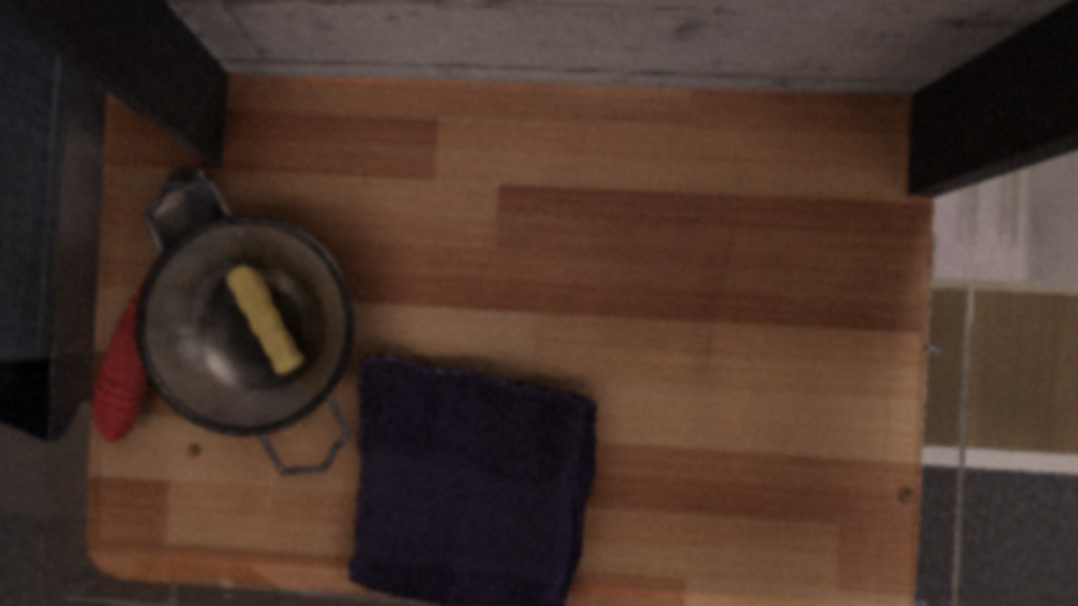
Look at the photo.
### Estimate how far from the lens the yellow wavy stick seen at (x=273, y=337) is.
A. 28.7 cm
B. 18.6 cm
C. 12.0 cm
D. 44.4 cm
A.

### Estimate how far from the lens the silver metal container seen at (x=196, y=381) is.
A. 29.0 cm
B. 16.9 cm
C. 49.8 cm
A.

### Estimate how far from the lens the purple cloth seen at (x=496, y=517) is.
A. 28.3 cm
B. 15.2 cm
A.

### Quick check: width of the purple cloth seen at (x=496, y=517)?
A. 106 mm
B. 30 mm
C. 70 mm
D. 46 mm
A.

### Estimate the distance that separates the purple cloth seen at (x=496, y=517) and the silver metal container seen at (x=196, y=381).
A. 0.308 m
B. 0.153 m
B.

